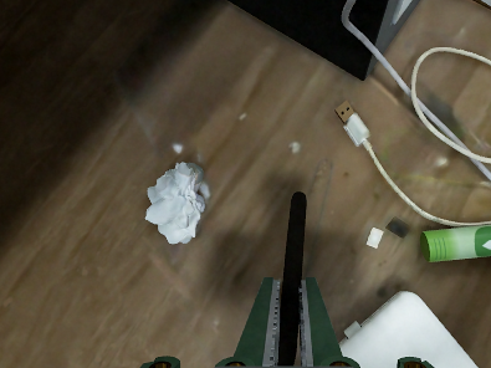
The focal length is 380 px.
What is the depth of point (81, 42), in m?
0.295
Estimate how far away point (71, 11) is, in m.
0.302
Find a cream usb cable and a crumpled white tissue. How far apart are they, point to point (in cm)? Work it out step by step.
Cream usb cable: at (484, 159), depth ≈ 22.6 cm
Crumpled white tissue: at (182, 187), depth ≈ 24.3 cm
Difference in the image plane ≈ 18.6 cm
Depth difference = 24.3 - 22.6 = 1.7 cm
Total distance = √(difference in the image plane² + depth difference²) = √(18.6² + 1.7²) = 18.7 cm
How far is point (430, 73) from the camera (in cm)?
27.8
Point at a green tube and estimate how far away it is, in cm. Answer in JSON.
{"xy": [431, 245], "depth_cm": 23.1}
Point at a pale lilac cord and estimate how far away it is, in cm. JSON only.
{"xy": [479, 164], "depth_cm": 24.4}
